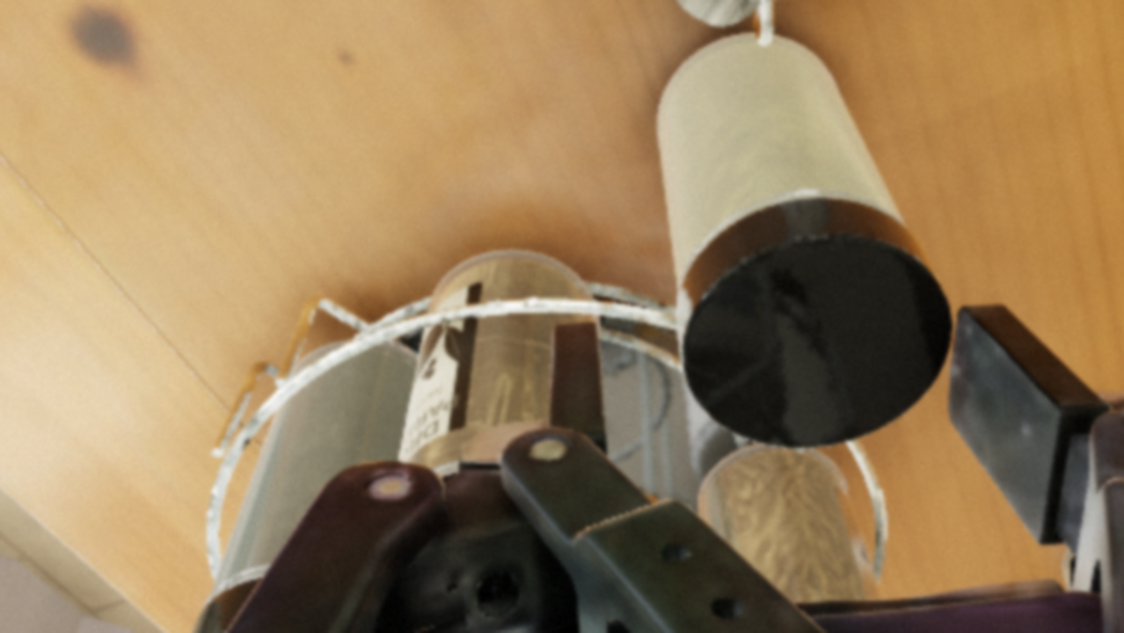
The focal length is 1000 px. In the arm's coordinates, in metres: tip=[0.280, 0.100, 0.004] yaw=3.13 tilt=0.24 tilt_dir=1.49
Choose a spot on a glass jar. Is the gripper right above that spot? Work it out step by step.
Glass jar: at (754, 103)
Spot straight below the gripper: (767, 335)
Gap right in the image ≈ 0.002 m
Gap up in the image ≈ 0.026 m
Image right, in the arm's axes = (cos(yaw), sin(yaw)) = (cos(3.13), sin(3.13)) = (-1.000, 0.012)
Image up, in the arm's axes = (-sin(yaw), cos(yaw)) = (-0.012, -1.000)
Move = gap right × image right + gap up × image up = 0.002 × (-1.000, 0.012) + 0.026 × (-0.012, -1.000) = (-0.002, -0.026) m
Target = tip + move = (0.280, 0.100) + (-0.002, -0.026) = (0.278, 0.074) m
Distance to move = √((-0.002)² + (-0.026)²) = 0.026 m
Lined up (within 0.02 m)? 0.026 ≥ 0.02, so no
